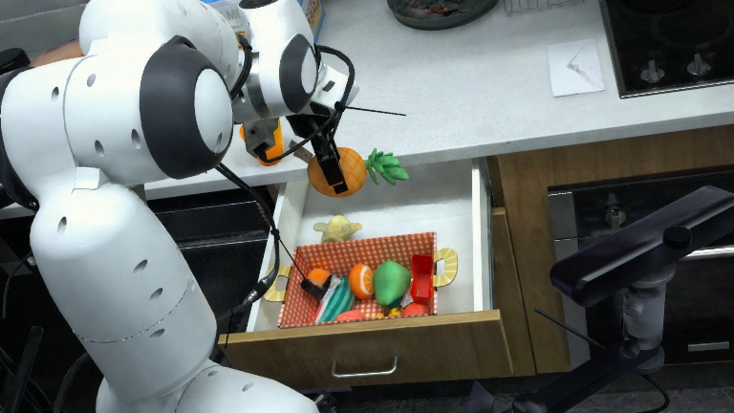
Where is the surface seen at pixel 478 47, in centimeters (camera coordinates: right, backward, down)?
(22.6, -157.5, -32.3)

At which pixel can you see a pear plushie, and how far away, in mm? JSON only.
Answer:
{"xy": [387, 276], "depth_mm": 1329}

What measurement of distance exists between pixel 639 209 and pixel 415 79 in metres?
0.497

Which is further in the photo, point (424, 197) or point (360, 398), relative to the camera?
point (360, 398)

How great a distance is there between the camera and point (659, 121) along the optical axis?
50.93 inches

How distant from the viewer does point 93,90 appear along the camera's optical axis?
602mm

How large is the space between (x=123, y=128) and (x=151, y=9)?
0.443 feet

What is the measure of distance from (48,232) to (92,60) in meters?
0.144

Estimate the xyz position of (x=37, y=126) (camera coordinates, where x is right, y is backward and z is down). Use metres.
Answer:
(-0.259, -0.611, -0.063)

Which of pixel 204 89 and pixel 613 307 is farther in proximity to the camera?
pixel 613 307

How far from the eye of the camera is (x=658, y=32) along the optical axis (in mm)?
1448

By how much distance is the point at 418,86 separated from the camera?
1.533 metres

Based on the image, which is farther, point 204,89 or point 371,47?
point 371,47

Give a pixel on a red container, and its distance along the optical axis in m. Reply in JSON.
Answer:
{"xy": [420, 277], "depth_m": 1.347}

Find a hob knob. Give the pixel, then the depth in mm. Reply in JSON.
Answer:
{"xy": [699, 66], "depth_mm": 1322}

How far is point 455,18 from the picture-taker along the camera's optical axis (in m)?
1.623

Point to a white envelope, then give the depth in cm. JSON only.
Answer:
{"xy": [583, 76], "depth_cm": 141.8}

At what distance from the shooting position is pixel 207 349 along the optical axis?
0.695 m

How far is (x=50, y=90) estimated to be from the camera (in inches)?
24.08

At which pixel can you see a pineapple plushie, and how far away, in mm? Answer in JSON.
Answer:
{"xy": [358, 174], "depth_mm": 1250}

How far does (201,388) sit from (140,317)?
159 mm

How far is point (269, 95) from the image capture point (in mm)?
985
